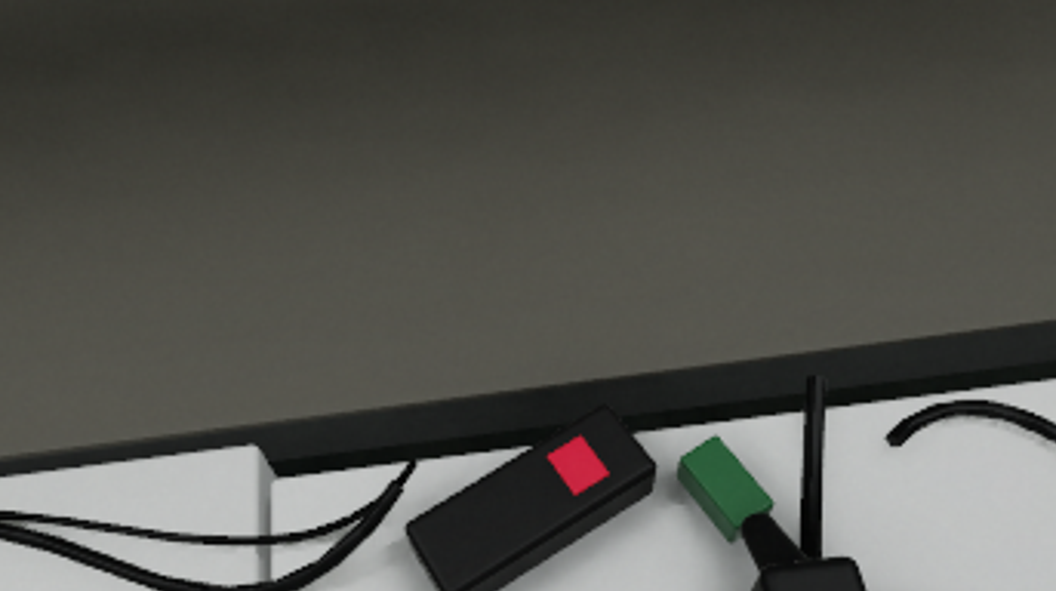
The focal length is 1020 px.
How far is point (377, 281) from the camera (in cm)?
29.8
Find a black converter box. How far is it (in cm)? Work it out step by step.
Pixel: (491, 537)
Opposite edges: (425, 574), (637, 439)
Span in the image = sqrt((637 - 425)^2 + (574 - 439)^2) = 251 px
True span ≈ 6.1 cm
Depth = focal length * true span / span in the image = 1020 * 6.1 / 251 = 24.8 cm
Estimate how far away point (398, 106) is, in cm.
33.6
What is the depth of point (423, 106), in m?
0.34
